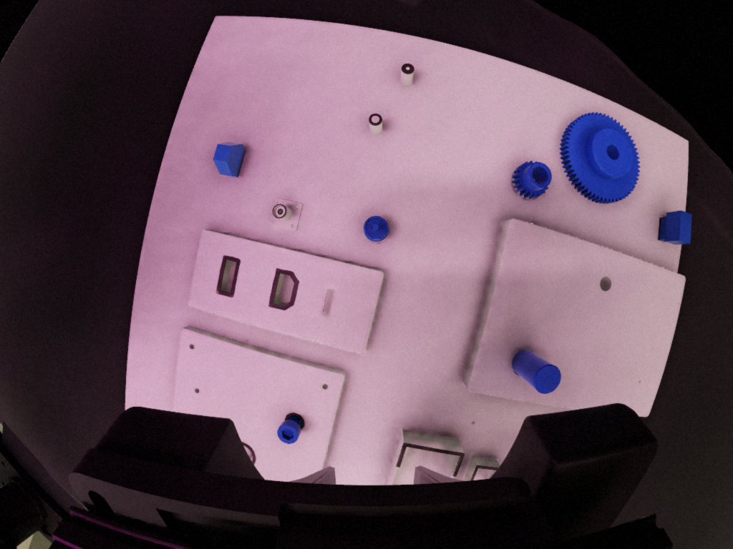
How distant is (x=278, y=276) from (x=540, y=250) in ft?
0.513

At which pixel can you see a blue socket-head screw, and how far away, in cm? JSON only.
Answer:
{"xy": [283, 432], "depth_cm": 20.6}

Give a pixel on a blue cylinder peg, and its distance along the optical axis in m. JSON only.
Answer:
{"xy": [523, 361], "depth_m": 0.194}

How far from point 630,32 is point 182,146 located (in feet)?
2.791

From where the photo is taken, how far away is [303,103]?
0.223 m

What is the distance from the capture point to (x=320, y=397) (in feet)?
0.721

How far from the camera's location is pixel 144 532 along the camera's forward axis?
0.034m

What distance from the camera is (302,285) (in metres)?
0.218

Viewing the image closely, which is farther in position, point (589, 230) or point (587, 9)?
point (587, 9)

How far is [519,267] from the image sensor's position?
0.207 meters

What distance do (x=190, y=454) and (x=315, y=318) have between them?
177 millimetres

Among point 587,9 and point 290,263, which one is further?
point 587,9

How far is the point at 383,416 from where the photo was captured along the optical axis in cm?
22.7

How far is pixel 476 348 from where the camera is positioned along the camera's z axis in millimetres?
214

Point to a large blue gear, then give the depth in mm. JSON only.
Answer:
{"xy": [599, 154], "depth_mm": 196}

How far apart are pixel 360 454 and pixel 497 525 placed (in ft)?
0.715

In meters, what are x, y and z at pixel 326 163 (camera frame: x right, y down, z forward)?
(-0.025, -0.068, 0.223)

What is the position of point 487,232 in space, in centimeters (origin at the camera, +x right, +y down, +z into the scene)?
(7.4, -2.6, 22.1)

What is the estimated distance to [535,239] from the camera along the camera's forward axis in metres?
0.206

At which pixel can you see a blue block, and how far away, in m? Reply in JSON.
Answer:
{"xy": [230, 165], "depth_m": 0.207}

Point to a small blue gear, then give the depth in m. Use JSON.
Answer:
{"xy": [542, 176], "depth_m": 0.205}

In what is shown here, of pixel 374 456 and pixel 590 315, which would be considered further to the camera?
pixel 374 456
